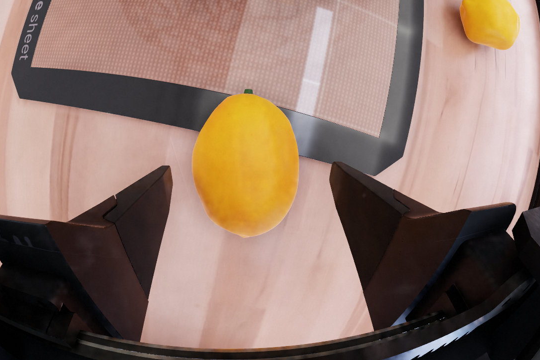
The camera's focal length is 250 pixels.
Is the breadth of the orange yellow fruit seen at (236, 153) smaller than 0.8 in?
No.

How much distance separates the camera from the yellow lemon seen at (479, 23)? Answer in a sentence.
From where the picture was taken, the yellow lemon seen at (479, 23) is about 3.9 in away.

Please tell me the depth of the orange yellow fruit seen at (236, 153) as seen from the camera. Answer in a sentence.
The orange yellow fruit seen at (236, 153) lies at roughly 3.8 in from the camera.

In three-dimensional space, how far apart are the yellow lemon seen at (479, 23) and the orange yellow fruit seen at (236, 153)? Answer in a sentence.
Going straight from the yellow lemon seen at (479, 23) to the orange yellow fruit seen at (236, 153) covers 8.1 in.

